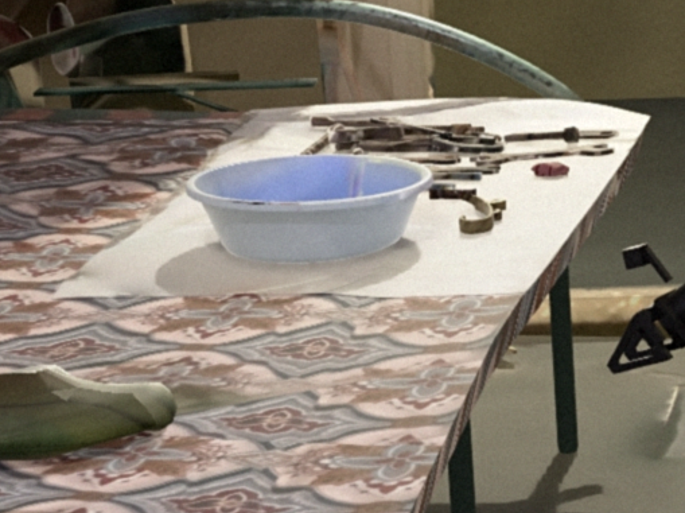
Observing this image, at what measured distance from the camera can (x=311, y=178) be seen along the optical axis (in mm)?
4464

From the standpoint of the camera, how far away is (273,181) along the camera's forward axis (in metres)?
4.455

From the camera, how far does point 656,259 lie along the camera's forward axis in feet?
13.206

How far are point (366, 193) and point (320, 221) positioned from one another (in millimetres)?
254

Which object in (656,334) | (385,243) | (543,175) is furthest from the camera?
(543,175)

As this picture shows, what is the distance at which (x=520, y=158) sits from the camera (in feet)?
15.490

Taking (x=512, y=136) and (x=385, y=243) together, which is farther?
(x=512, y=136)

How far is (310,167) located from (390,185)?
0.401ft

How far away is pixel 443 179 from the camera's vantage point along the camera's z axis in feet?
15.211

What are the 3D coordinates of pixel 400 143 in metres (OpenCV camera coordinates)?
(0.083, -0.163, 4.813)

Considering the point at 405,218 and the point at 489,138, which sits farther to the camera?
the point at 489,138

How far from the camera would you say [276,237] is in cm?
421.5

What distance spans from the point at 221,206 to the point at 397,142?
0.679 metres

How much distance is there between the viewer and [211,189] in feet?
14.376

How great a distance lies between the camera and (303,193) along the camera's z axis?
4.460 m

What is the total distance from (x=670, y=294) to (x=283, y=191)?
2.165 ft

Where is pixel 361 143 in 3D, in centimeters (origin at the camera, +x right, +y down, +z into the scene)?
(2.7, -16.4, 484.4)
